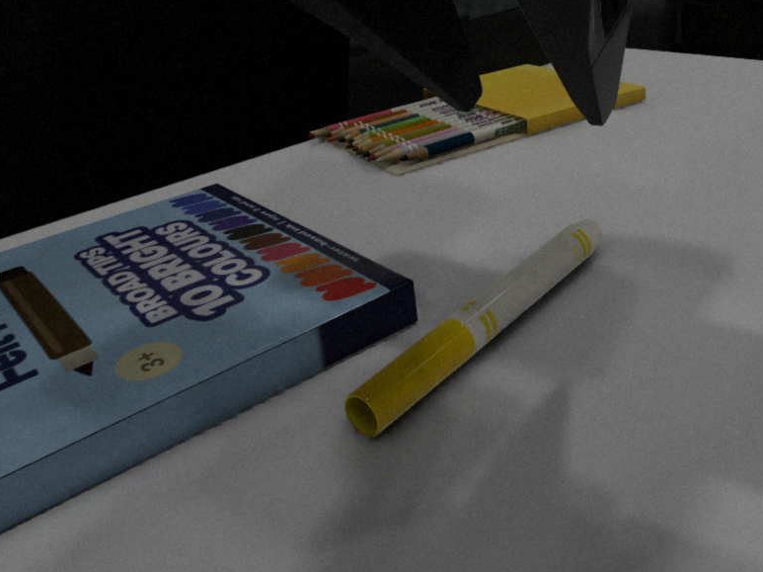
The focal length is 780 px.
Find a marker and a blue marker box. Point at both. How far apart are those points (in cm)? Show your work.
Marker: at (525, 286), depth: about 27.0 cm
Blue marker box: at (177, 312), depth: about 26.5 cm
Offset across the image: about 11.9 cm
Depth offset = 27.0 - 26.5 = 0.5 cm
Total distance = sqrt(offset across the image^2 + depth offset^2) = sqrt(11.9^2 + 0.5^2) = 11.9 cm
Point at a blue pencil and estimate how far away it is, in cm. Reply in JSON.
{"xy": [504, 128], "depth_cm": 46.5}
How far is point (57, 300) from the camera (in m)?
0.281
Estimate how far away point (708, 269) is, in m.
0.293
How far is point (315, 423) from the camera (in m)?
0.231
